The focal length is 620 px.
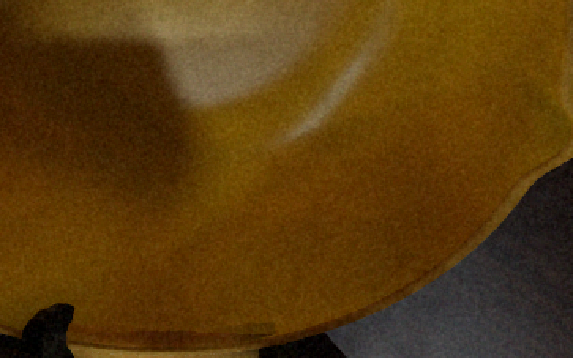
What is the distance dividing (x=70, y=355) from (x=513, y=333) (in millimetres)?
78

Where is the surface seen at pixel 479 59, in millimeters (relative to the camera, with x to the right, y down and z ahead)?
(18, -11, 58)

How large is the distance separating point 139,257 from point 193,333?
0.043 ft

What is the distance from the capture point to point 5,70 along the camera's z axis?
72 mm

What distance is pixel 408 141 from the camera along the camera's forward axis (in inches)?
2.70

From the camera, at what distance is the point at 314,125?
0.259ft

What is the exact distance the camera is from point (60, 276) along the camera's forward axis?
70 mm

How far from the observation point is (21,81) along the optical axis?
0.074m

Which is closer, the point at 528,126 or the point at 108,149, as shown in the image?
the point at 528,126

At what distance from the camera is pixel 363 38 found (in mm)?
72

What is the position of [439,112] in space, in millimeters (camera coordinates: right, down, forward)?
(16, -7, 65)

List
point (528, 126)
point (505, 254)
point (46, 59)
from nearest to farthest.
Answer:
point (528, 126)
point (46, 59)
point (505, 254)

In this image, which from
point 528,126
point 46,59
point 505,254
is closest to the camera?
point 528,126

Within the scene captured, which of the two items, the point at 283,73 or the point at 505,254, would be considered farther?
the point at 505,254

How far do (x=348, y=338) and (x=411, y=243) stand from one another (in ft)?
0.174

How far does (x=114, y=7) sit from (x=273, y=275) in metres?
0.036

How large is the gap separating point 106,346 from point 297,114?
36 mm

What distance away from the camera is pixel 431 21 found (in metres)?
0.066

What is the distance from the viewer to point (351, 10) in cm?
7.1

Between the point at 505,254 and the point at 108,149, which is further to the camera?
the point at 505,254

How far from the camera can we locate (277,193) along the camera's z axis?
7.9 cm

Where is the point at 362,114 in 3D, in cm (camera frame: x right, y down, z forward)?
(0.9, -0.8, 7.5)

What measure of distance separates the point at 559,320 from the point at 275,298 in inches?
2.52
